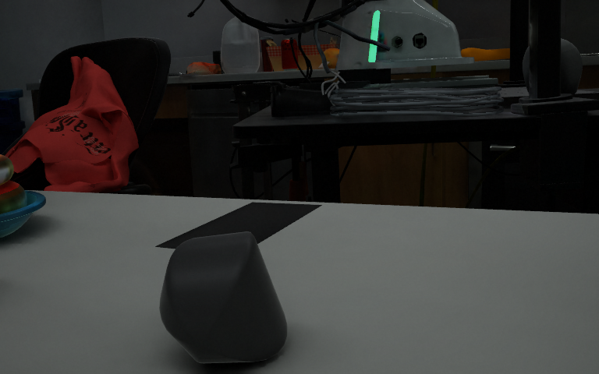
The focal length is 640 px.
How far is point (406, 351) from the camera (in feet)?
0.598

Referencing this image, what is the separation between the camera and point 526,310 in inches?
8.21

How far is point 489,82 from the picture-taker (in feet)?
3.213

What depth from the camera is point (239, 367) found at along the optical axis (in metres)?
0.176

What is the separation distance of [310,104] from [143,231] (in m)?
0.539

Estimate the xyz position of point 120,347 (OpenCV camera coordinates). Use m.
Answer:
(-0.054, 0.049, 0.193)

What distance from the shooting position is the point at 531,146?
1.122 metres

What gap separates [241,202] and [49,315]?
19.4 centimetres

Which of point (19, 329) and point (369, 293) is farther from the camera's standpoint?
point (369, 293)

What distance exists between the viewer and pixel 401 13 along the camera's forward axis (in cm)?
95.2

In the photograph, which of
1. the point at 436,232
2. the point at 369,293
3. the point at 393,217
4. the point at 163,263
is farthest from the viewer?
the point at 393,217

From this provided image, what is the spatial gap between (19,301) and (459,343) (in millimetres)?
160

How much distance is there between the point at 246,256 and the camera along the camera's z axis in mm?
170

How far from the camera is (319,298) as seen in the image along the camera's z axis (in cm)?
22.7

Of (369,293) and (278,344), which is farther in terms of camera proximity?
(369,293)

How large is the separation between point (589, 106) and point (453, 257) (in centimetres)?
53.4

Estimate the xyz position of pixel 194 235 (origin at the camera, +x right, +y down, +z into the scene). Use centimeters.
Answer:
(-5.3, 2.5, 32.4)
